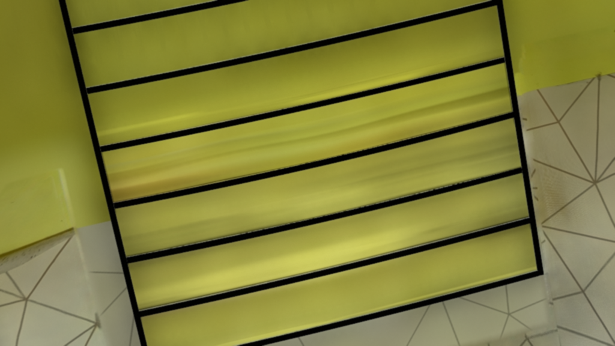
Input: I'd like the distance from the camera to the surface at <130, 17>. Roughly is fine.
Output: ~380 cm
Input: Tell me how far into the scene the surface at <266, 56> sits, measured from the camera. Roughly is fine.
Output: ~388 cm
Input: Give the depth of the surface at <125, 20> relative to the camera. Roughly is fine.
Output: ~380 cm
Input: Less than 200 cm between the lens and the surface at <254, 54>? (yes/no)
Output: no
